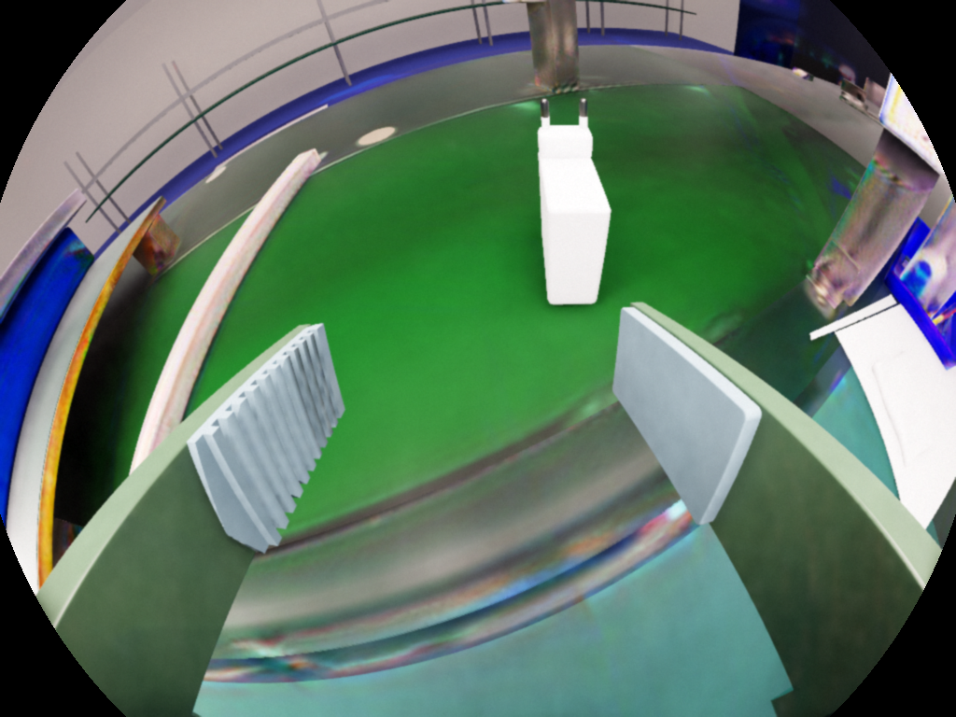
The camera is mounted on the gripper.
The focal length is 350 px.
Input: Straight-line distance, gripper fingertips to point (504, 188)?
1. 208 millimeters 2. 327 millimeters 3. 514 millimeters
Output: 1.
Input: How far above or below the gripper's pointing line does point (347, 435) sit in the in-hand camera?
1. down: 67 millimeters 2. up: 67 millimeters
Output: 1.
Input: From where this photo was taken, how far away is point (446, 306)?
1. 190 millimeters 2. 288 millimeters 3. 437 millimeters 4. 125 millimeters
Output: 1.
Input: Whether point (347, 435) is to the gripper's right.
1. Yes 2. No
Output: 2.
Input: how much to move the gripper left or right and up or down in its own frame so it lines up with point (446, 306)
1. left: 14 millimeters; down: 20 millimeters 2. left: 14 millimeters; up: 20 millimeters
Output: 1.
